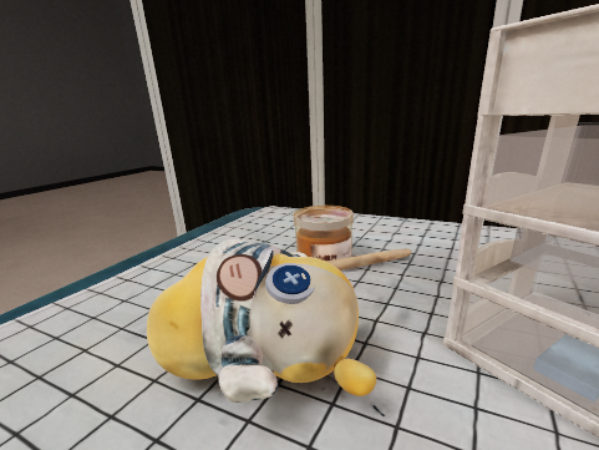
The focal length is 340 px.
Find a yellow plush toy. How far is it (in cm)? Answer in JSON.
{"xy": [287, 333], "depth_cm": 22.5}
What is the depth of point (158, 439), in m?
0.228
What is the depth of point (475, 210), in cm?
25.0
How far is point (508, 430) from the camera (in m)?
0.225
